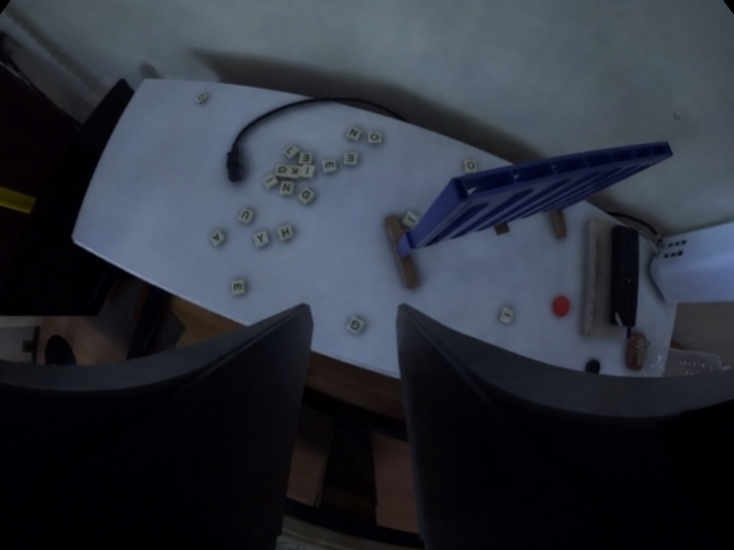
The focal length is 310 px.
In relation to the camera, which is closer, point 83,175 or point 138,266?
point 138,266

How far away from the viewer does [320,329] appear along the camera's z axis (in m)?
0.406

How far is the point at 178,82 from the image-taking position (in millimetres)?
432

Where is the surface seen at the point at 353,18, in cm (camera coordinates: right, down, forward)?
(-1.9, -35.0, 32.2)

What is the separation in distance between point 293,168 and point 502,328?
1.232 feet

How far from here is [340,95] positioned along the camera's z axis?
52.5 centimetres

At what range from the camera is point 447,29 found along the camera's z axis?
0.292m

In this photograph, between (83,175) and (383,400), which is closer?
(83,175)

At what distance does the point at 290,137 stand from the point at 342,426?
659mm

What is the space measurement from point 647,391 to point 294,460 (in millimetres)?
1195

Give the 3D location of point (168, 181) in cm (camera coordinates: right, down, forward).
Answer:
(-32.2, -15.1, 41.7)

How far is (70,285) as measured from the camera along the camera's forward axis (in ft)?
2.364

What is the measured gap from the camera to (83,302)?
2.703ft

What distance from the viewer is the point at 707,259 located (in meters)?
0.272

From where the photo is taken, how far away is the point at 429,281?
1.357 ft

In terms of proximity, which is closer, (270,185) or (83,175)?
(270,185)

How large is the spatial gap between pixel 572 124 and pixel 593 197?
20.7cm

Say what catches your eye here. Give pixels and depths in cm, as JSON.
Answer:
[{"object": "black power cable", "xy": [235, 174], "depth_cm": 39.7}, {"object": "black remote keypad", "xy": [627, 237], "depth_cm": 37.2}, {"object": "beige book", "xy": [595, 284], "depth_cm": 39.0}, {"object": "blue slatted rack", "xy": [587, 168], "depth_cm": 17.4}]
